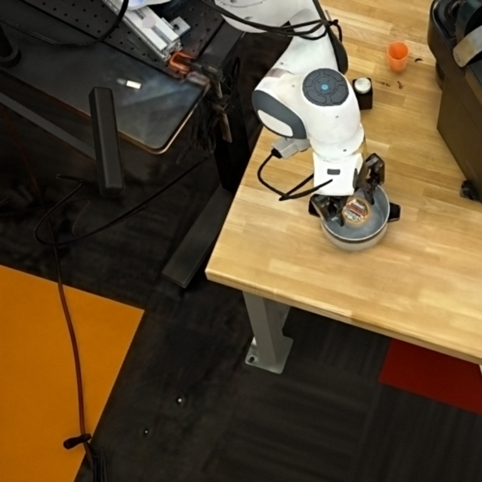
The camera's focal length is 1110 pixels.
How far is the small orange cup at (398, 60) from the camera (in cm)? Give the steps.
Actual size: about 5.9 cm
Edge pixels: (398, 41), (398, 72)
Apparent size = 72 - 41 = 31 px
Depth = focal length * actual size / apparent size = 1110 * 5.9 / 31 = 211.3 cm
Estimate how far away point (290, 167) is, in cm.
205.6
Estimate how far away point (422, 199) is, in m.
2.02
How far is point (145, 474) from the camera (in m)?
2.58
